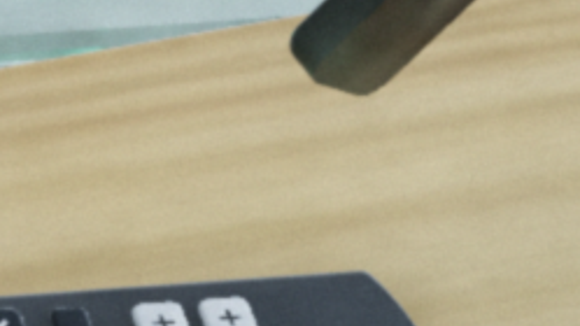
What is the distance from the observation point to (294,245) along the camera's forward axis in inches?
23.77

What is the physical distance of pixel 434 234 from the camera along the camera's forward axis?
0.61m

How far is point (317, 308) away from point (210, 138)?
56mm

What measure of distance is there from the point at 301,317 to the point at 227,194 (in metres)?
0.04

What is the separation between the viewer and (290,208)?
61.1 cm

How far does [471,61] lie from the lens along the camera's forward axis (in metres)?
0.65

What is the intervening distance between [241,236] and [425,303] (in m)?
0.03

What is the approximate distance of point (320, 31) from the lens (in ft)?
1.62

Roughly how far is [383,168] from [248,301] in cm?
5.6

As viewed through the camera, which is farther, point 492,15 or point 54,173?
point 492,15

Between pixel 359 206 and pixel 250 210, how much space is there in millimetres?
18

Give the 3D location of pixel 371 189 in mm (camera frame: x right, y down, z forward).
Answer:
(13, 4, 618)

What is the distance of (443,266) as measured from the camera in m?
0.60

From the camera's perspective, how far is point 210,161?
61.7 cm

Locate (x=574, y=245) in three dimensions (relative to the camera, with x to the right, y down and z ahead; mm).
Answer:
(44, 13, 614)

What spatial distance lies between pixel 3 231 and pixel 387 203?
62mm

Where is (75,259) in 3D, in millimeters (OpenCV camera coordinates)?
(-32, 15, 594)

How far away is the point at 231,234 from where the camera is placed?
23.77 inches

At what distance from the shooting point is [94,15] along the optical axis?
0.95m
